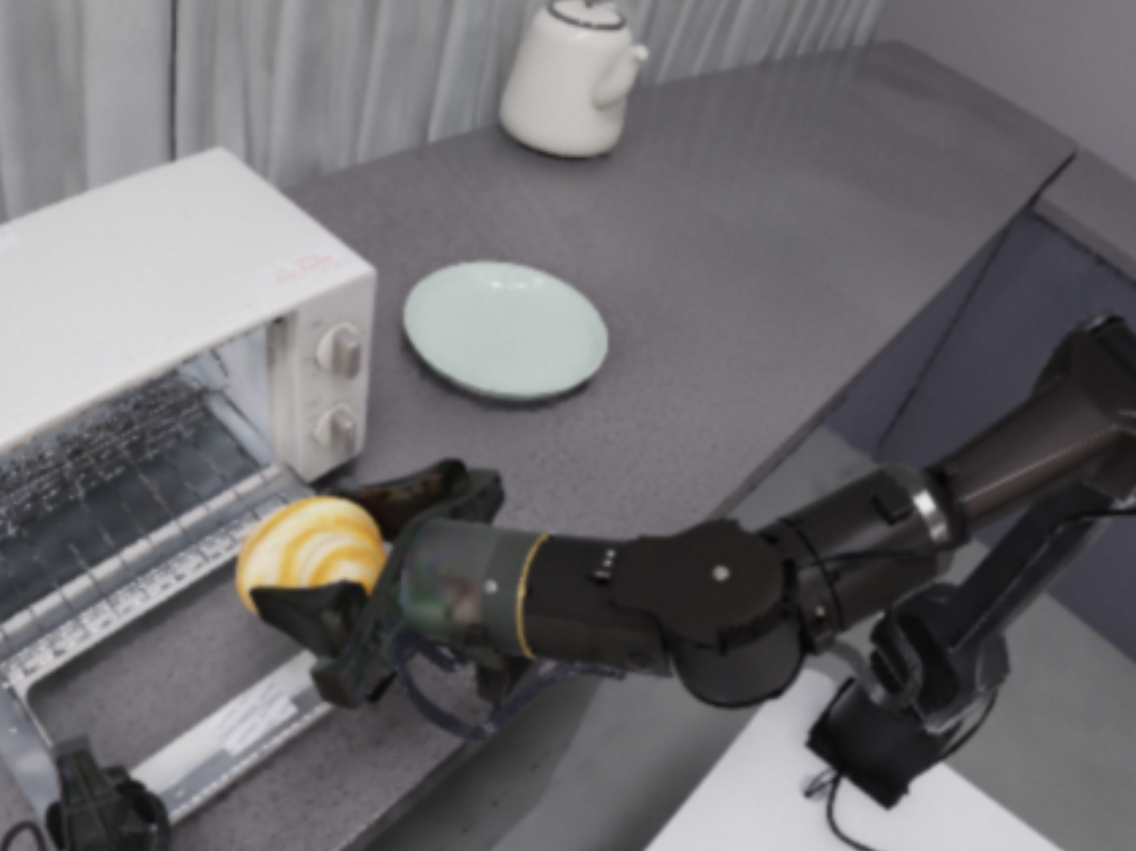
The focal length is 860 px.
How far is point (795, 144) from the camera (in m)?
1.358
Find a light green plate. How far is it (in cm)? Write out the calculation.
Pixel: (538, 331)
Edge pixels: (406, 331), (606, 331)
Size in the image = 606 − 406 = 200 px
Real size ≈ 19.3 cm
Distance = focal length × real size / size in the image = 860 × 19.3 / 200 = 83.0 cm
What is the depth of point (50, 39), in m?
0.598
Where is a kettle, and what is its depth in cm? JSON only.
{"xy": [549, 115], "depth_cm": 105.7}
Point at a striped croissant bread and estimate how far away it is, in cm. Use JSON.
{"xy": [307, 548], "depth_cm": 39.4}
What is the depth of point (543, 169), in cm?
108.5
